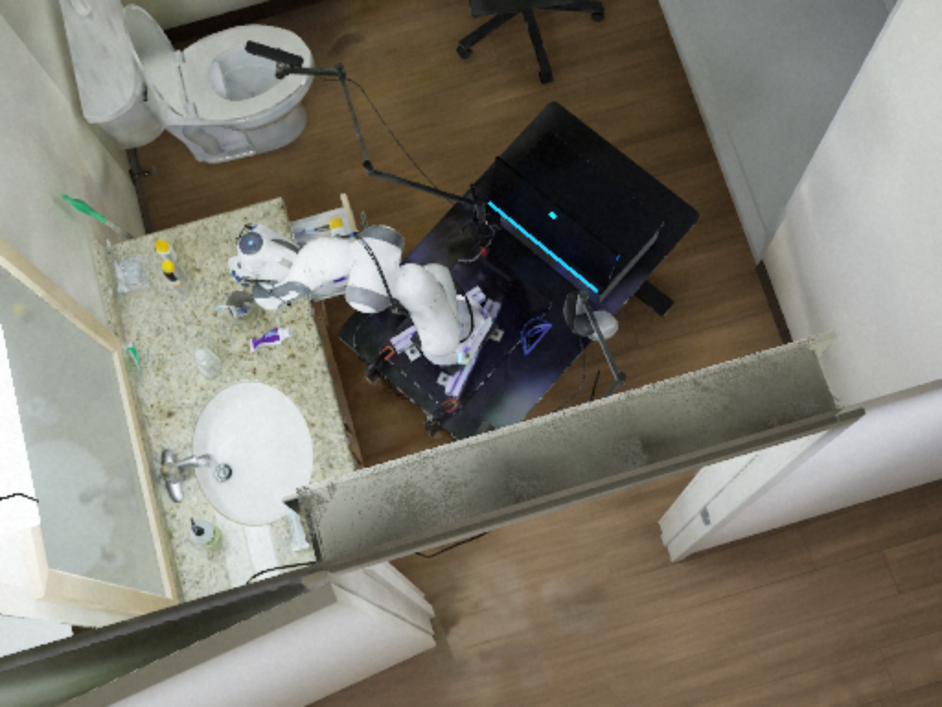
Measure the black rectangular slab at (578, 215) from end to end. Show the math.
Physical span ≈ 45.0 cm
Edge pixels: (516, 165), (632, 258)
Apparent span = sqrt((632 - 516)^2 + (258 - 165)^2) = 149 px
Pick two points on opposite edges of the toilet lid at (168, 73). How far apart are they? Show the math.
Physical span ≈ 43.8 cm
Edge pixels: (127, 5), (194, 117)
Apparent span = sqrt((194 - 127)^2 + (117 - 5)^2) = 131 px
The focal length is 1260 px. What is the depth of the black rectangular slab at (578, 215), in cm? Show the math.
Depth = focal length * physical span / apparent span = 1260 * 45.0 / 149 = 380.5 cm
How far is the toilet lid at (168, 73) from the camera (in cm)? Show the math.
Depth = focal length * physical span / apparent span = 1260 * 43.8 / 131 = 421.3 cm
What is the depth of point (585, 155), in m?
3.923
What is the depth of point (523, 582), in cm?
429.9
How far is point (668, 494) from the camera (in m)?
4.355
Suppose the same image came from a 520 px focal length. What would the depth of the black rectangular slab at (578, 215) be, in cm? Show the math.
Depth = focal length * physical span / apparent span = 520 * 45.0 / 149 = 157.0 cm
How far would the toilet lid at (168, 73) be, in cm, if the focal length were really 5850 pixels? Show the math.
Depth = focal length * physical span / apparent span = 5850 * 43.8 / 131 = 1956.0 cm
